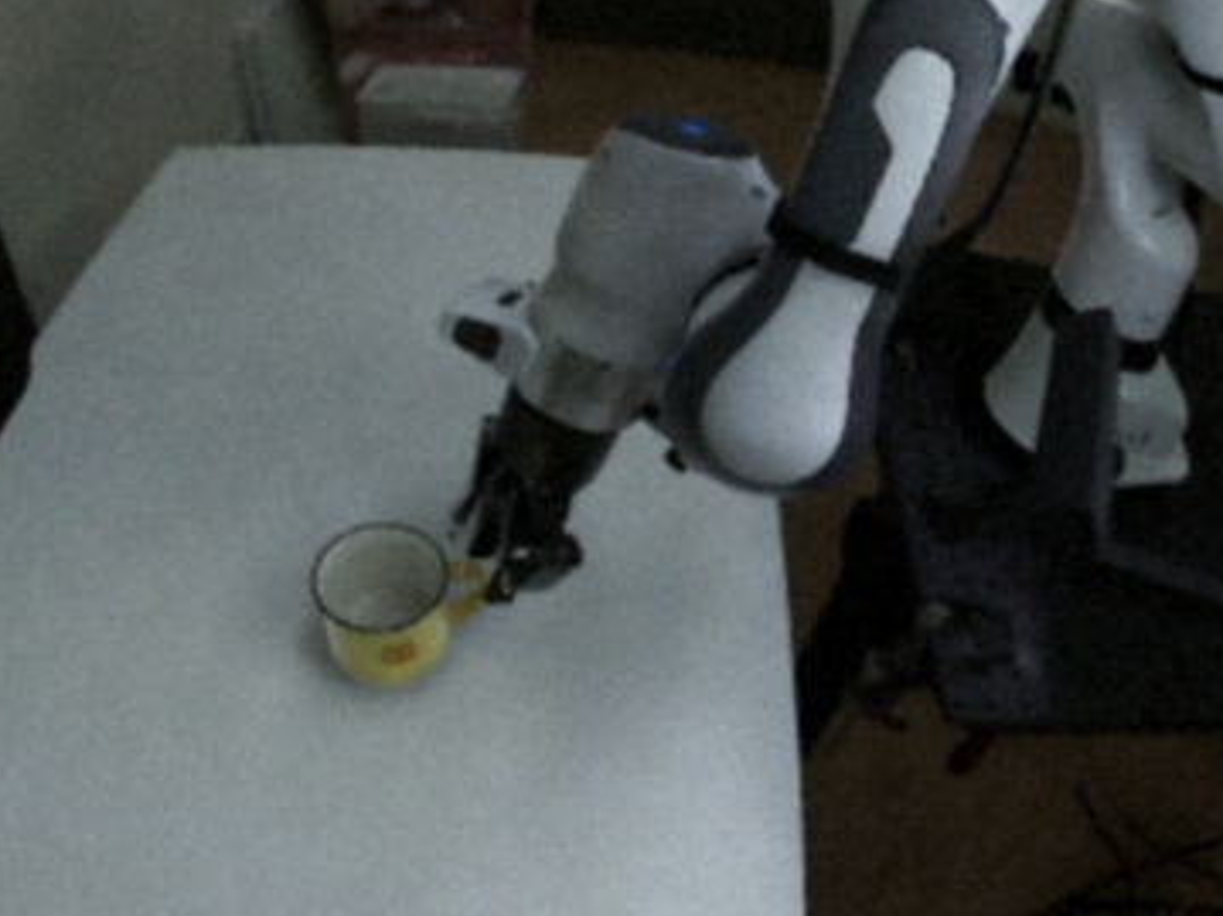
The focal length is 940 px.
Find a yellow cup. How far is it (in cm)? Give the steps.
Pixel: (379, 638)
Endpoints: (337, 657), (432, 541)
Apparent span = √((432 − 337)² + (657 − 541)²) = 150 px
Actual span ≈ 10.8 cm
Distance from the camera = focal length × actual span / apparent span = 940 × 10.8 / 150 = 67.7 cm
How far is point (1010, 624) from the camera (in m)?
0.667
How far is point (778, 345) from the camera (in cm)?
37.7
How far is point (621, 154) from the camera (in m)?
0.426
